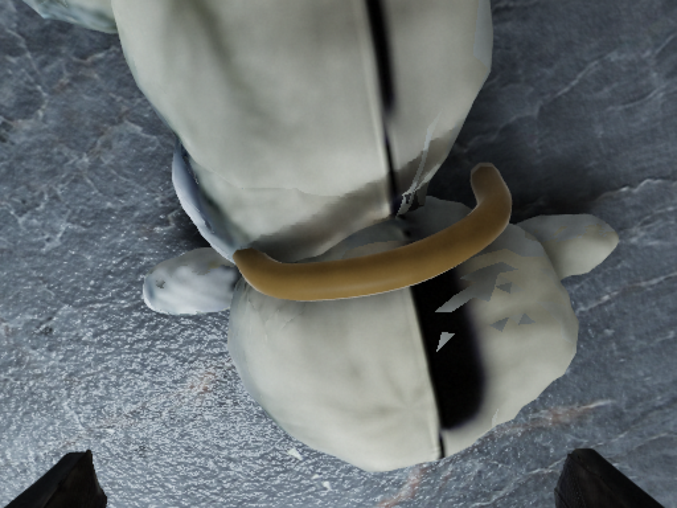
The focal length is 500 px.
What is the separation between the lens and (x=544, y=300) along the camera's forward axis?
0.151 meters

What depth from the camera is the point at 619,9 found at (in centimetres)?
17.4

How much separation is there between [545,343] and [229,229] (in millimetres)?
100

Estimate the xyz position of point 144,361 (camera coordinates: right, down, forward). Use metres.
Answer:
(-0.085, 0.047, 0.219)

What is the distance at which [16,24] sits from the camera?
17.2 centimetres

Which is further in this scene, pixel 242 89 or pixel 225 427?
pixel 225 427

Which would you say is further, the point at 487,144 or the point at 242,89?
the point at 487,144

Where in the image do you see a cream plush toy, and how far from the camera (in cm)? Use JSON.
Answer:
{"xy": [321, 310], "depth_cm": 14.0}

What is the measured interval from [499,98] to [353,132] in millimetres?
86

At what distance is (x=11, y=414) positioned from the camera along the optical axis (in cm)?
22.8

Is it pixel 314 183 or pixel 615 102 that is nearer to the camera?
pixel 314 183

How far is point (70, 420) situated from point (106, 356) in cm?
4.0

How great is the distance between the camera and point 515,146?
189mm

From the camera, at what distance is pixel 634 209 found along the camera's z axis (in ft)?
0.653

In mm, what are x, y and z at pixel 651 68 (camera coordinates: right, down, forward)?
(112, -67, 180)

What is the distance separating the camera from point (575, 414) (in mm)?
233

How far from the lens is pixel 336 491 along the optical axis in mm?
247

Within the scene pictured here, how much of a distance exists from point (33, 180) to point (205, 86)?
110 millimetres
